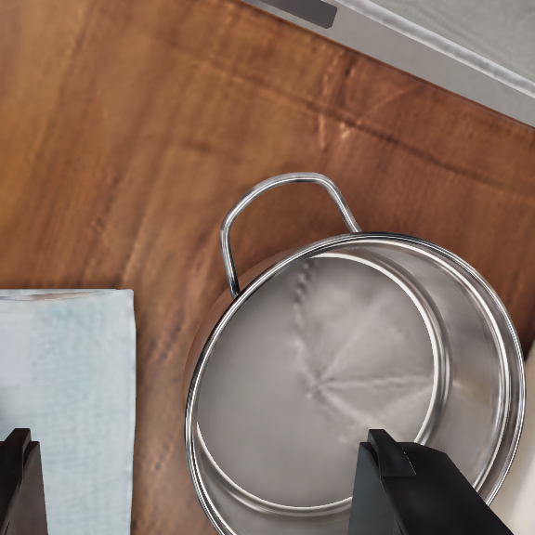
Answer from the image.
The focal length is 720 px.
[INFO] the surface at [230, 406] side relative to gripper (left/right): right
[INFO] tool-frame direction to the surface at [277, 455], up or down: down
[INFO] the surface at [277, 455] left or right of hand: right
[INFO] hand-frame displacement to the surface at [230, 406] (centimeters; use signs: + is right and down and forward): (1.3, 4.3, 9.0)
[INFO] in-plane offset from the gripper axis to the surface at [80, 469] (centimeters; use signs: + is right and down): (-3.1, 5.2)
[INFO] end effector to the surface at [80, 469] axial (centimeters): 7.1
